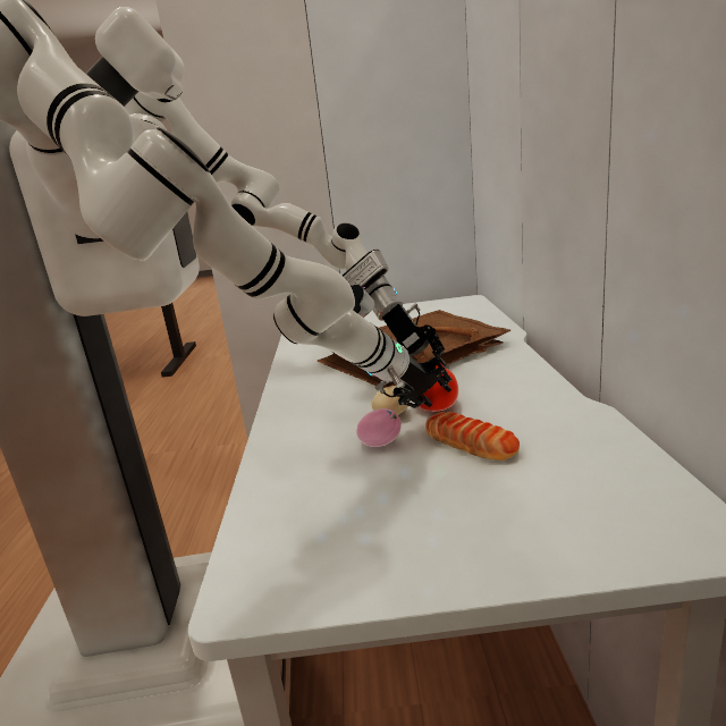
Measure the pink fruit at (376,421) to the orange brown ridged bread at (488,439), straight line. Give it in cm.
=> 16.5
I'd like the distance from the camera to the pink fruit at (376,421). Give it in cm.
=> 80.7
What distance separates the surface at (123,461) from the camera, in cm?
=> 94.5
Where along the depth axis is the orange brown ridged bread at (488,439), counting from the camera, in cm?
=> 75.9
